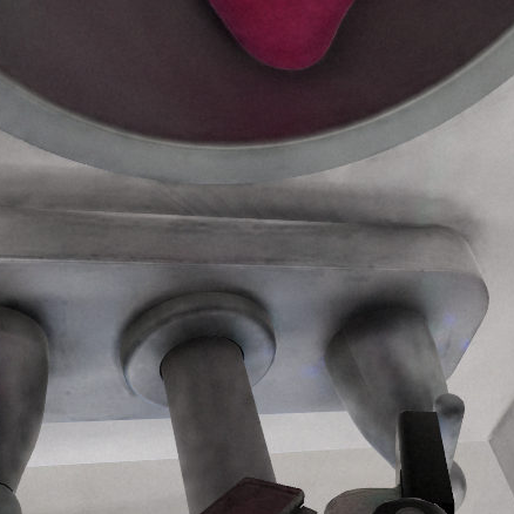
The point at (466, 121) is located 8.5 centimeters from the end effector's fingertips.
